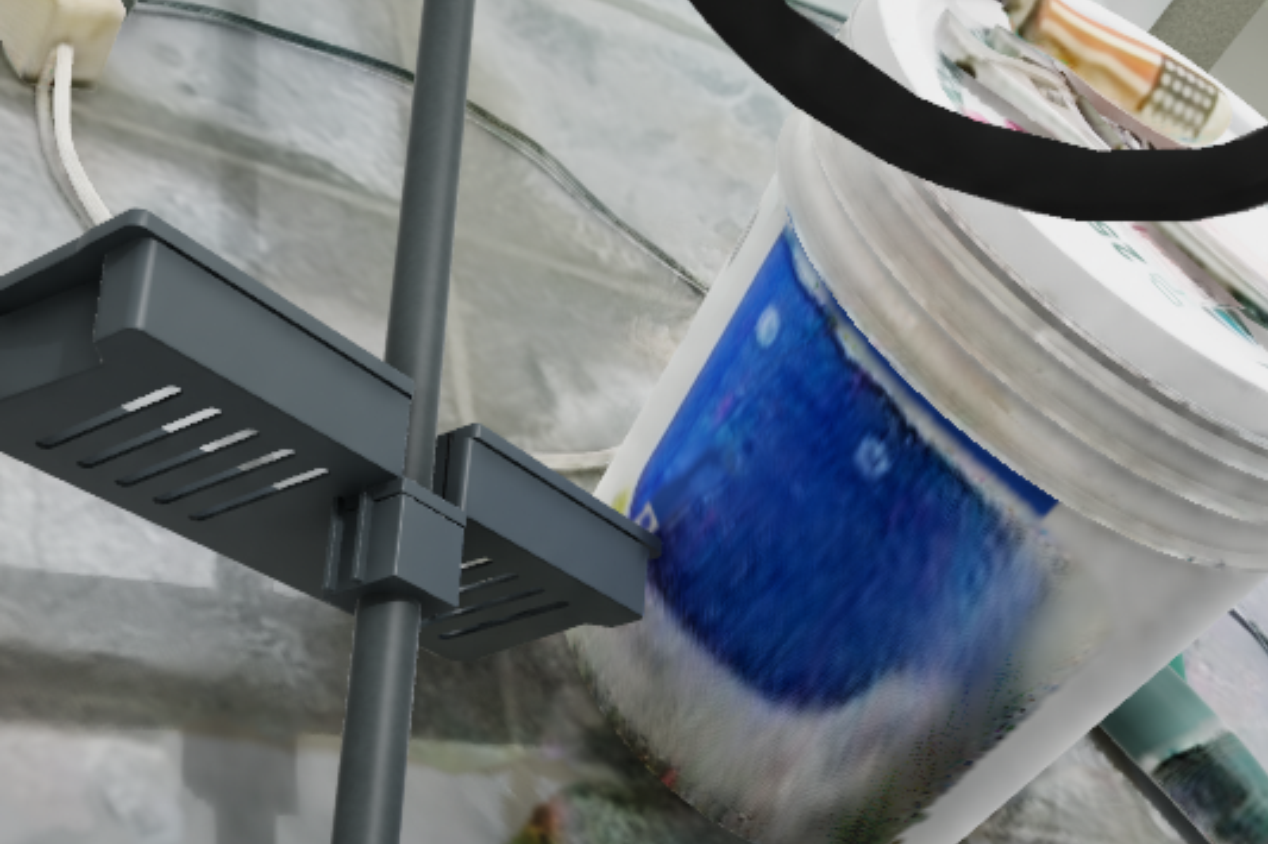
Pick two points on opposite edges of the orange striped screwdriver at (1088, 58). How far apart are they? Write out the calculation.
Actual span ≈ 2.6 cm
Opposite edges: (1077, 77), (1109, 26)
Span in pixels = √((1109 − 1077)² + (77 − 26)²) = 60 px
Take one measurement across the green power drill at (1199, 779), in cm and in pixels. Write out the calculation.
Actual span ≈ 5.5 cm
Opposite edges: (1173, 802), (1244, 741)
Span in pixels = √((1244 − 1173)² + (802 − 741)²) = 94 px
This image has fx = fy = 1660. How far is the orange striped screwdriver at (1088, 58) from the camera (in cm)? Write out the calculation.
Distance from the camera = focal length × actual span ÷ span in pixels = 1660 × 2.6 ÷ 60 = 71.9 cm
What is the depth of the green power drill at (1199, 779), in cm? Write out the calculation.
Distance from the camera = focal length × actual span ÷ span in pixels = 1660 × 5.5 ÷ 94 = 97.1 cm
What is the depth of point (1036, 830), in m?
0.914
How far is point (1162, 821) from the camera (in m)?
0.982
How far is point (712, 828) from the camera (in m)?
0.787
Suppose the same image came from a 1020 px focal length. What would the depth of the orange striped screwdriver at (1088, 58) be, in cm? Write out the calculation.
Distance from the camera = focal length × actual span ÷ span in pixels = 1020 × 2.6 ÷ 60 = 44.2 cm
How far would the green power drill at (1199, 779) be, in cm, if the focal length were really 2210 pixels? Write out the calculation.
Distance from the camera = focal length × actual span ÷ span in pixels = 2210 × 5.5 ÷ 94 = 129.3 cm
